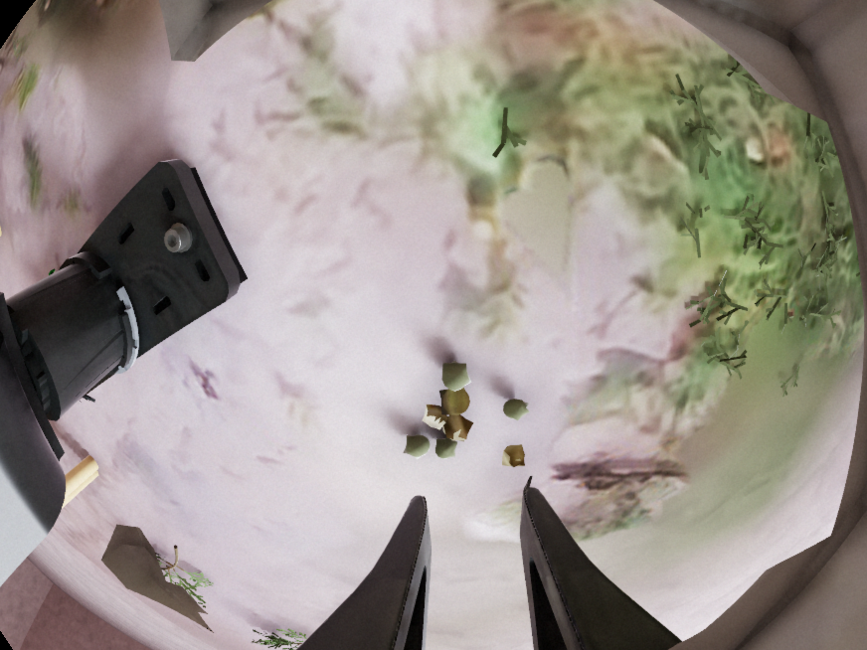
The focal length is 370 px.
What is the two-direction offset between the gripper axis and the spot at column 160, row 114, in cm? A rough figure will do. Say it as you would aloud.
Fifteen centimetres left, then thirteen centimetres up

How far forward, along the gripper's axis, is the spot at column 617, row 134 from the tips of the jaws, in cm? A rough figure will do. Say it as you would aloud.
Nine centimetres

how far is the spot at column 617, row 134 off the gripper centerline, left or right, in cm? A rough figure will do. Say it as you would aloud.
Six centimetres right

